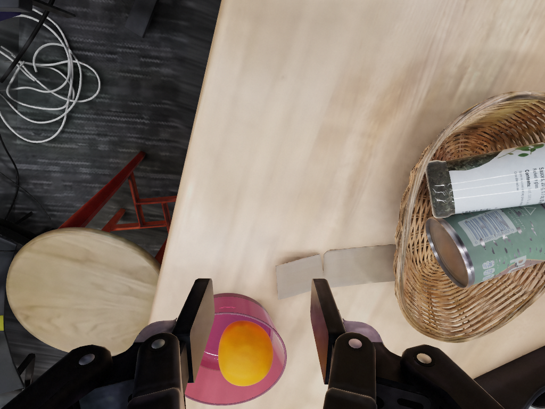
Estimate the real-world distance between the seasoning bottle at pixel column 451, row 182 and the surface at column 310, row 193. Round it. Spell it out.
Twelve centimetres.

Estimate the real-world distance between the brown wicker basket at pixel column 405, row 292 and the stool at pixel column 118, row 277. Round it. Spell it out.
Fifty-nine centimetres.

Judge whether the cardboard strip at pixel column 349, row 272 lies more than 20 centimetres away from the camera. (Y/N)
Y.

